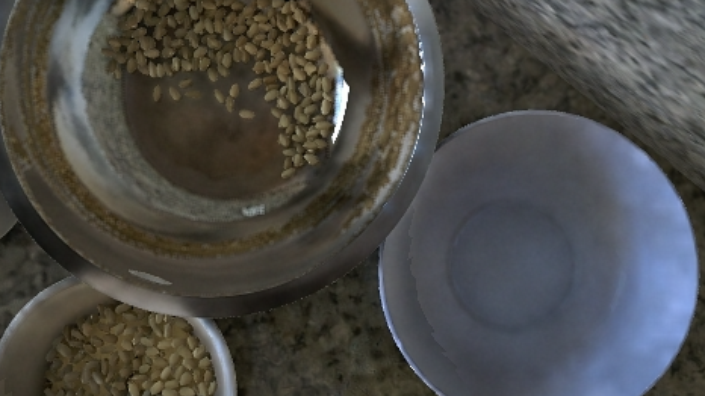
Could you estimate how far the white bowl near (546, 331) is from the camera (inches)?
20.6 inches.
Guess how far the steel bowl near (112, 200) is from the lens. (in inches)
19.7 inches.
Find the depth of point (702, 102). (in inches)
16.9 inches.
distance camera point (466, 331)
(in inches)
20.4 inches.
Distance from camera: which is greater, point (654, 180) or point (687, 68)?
Point (654, 180).
